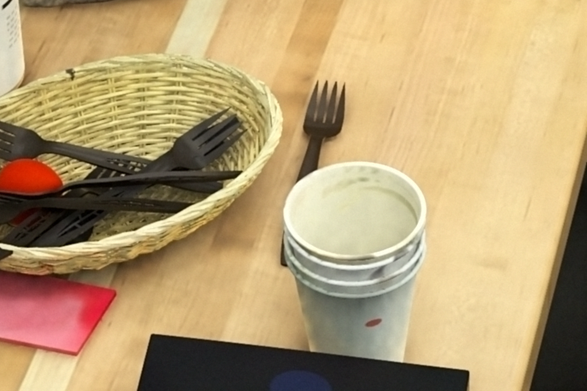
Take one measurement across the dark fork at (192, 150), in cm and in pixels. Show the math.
Actual size ≈ 2.5 cm
Endpoints: (182, 135), (204, 167)
Size in the image = √((204 - 182)² + (167 - 135)²) = 39 px
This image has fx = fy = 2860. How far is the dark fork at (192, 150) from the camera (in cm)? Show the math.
Distance = focal length × actual size / size in the image = 2860 × 2.5 / 39 = 183.3 cm
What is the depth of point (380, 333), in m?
1.641
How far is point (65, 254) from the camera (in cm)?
169.7
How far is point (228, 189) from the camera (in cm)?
173.1
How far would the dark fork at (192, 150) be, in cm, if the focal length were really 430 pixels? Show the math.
Distance = focal length × actual size / size in the image = 430 × 2.5 / 39 = 27.6 cm
